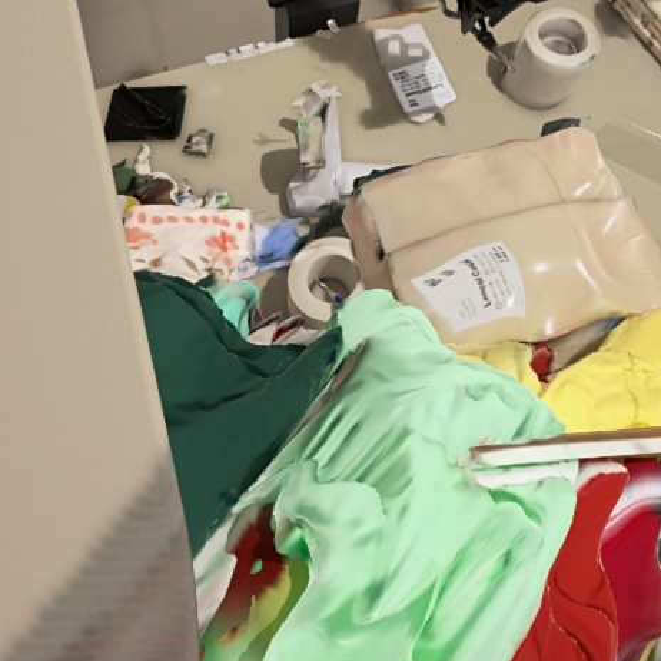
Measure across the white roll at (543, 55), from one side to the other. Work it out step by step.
Actual size ≈ 11.7 cm
Opposite edges: (519, 38), (578, 80)
Apparent size = sqrt((578 - 519)^2 + (80 - 38)^2) = 72 px
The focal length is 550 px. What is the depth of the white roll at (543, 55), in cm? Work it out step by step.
Depth = focal length * actual size / apparent size = 550 * 11.7 / 72 = 89.4 cm
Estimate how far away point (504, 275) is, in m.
0.665
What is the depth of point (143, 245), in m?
0.795
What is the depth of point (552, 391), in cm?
55.4
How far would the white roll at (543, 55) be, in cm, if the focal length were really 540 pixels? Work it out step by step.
Depth = focal length * actual size / apparent size = 540 * 11.7 / 72 = 87.8 cm
